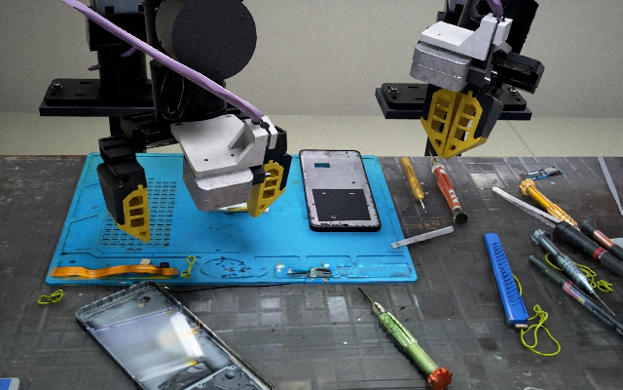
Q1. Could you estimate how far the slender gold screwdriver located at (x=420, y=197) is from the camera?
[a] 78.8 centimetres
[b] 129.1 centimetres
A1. [a] 78.8 centimetres

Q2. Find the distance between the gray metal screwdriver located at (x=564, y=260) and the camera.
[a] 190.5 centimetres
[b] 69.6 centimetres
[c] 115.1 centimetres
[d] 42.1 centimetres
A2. [b] 69.6 centimetres

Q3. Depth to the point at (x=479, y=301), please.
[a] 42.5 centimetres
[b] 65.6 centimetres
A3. [b] 65.6 centimetres

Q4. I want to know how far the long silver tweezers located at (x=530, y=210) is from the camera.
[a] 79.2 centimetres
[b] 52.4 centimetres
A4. [a] 79.2 centimetres

